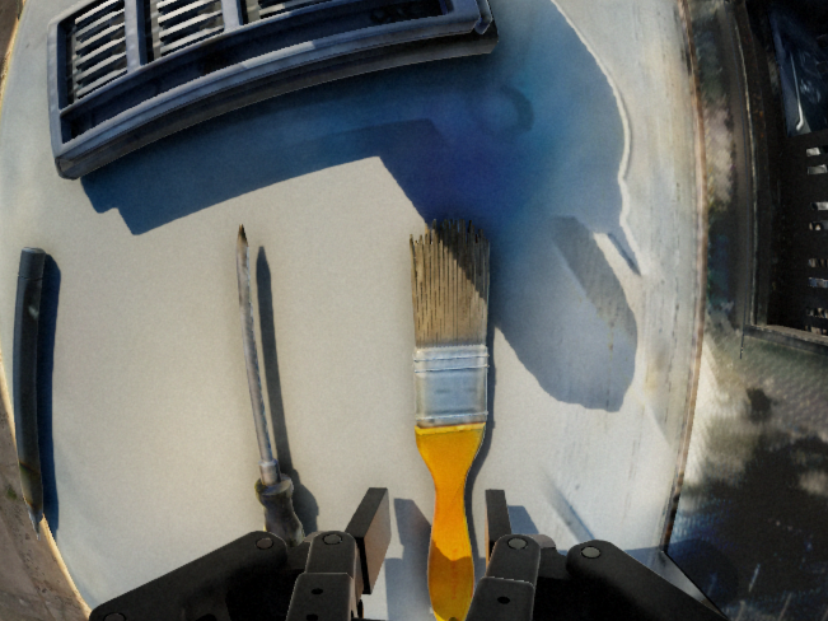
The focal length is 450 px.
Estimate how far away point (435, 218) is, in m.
0.15
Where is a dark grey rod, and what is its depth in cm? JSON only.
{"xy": [28, 474], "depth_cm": 12.6}
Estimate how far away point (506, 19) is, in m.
0.15
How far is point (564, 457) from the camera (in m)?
0.18
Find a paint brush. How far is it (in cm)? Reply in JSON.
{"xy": [454, 304], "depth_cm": 15.2}
